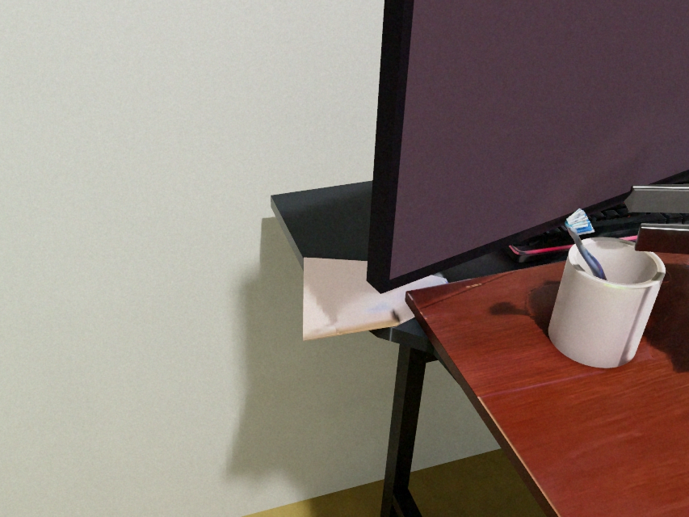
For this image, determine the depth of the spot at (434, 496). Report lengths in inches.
56.0
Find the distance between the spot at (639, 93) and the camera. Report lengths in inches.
26.3
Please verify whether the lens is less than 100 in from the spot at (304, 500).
yes
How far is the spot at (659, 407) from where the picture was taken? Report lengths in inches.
24.9
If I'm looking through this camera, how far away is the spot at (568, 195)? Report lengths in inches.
27.1
